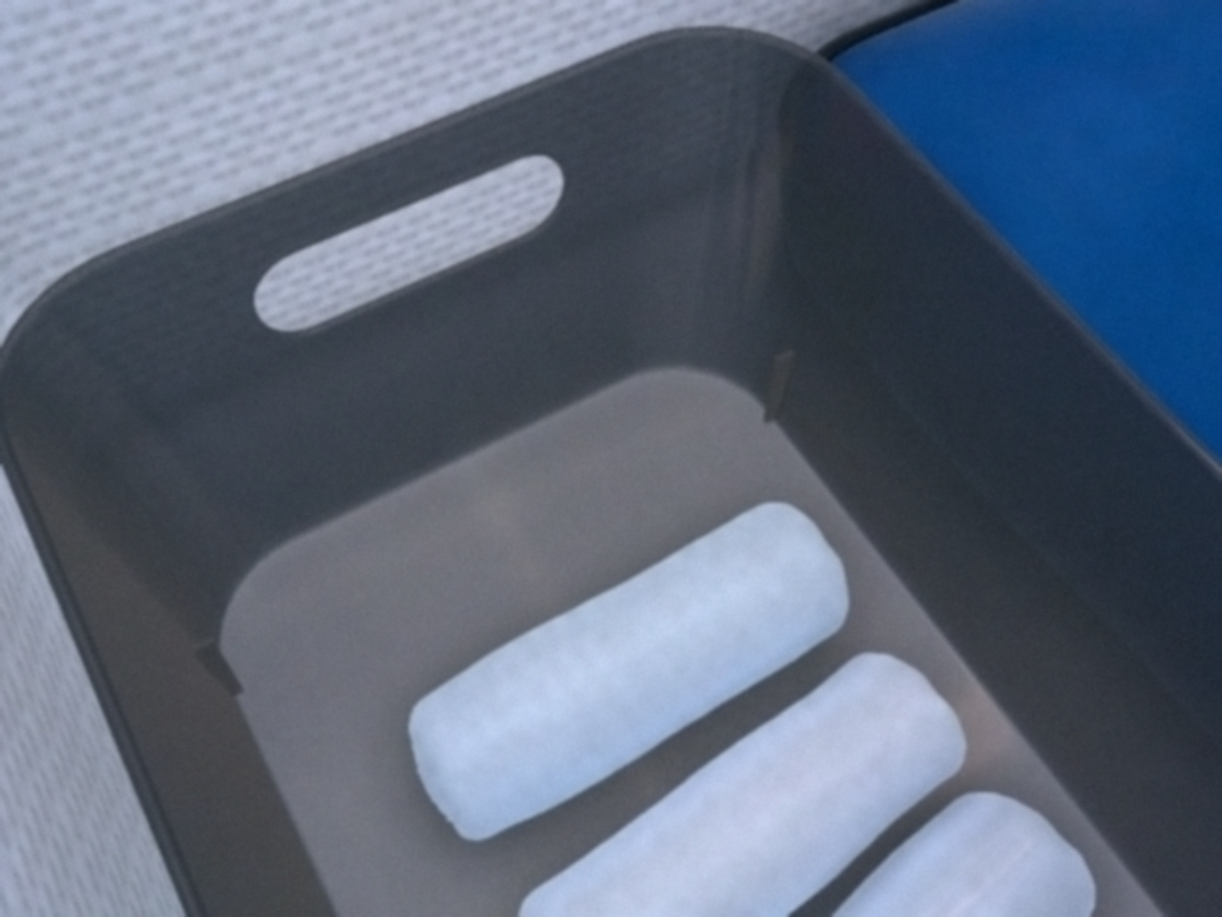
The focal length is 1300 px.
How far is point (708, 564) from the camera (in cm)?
22.2
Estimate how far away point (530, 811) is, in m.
0.211
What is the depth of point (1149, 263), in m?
0.217
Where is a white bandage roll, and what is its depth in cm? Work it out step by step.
Pixel: (552, 721)
Edges: (425, 785), (833, 552)
Span in pixels = sqrt((833 - 425)^2 + (785 - 552)^2) = 470 px
Actual span: about 7.9 cm
Distance from the camera = focal length * actual span / span in pixels = 1300 * 7.9 / 470 = 21.9 cm
